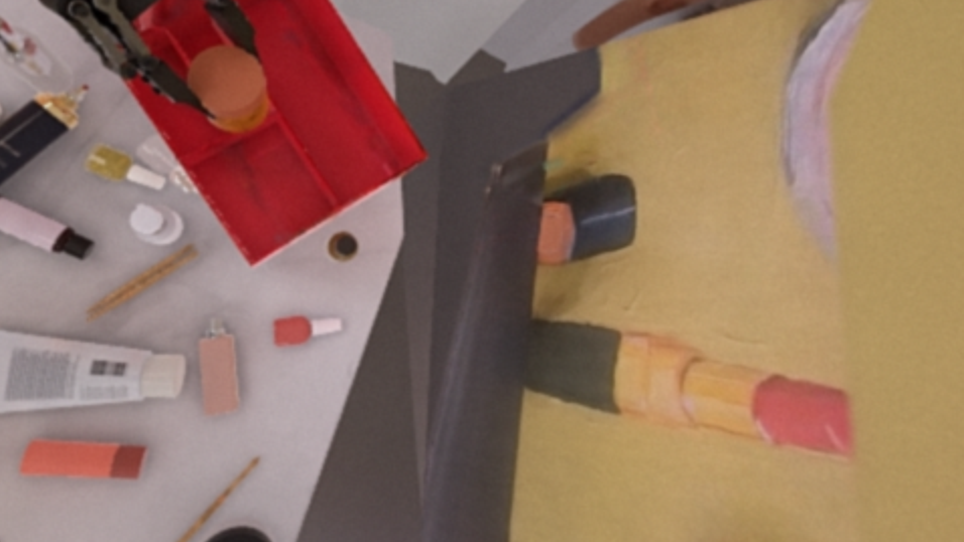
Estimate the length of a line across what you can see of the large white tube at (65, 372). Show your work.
True span ≈ 6.3 cm
Opposite edges: (61, 406), (70, 340)
Apparent span = sqrt((70 - 61)^2 + (406 - 340)^2) = 67 px
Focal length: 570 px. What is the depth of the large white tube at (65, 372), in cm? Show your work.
Depth = focal length * true span / apparent span = 570 * 6.3 / 67 = 53.6 cm
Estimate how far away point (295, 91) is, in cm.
54.7
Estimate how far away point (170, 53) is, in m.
0.512
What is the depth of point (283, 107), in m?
0.542
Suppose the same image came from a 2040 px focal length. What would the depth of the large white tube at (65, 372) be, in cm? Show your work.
Depth = focal length * true span / apparent span = 2040 * 6.3 / 67 = 191.8 cm
